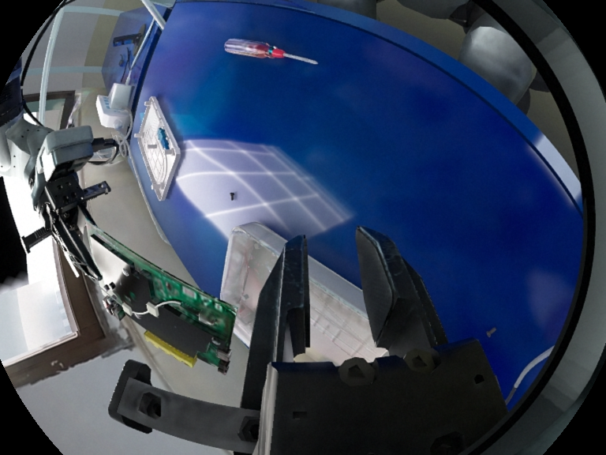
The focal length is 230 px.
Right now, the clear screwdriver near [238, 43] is 21.1cm from the gripper tips.
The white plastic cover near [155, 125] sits 28.8cm from the camera.
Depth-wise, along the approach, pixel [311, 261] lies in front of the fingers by 5.4cm.
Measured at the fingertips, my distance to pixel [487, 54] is 26.1cm.
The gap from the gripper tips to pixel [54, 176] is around 22.6cm.
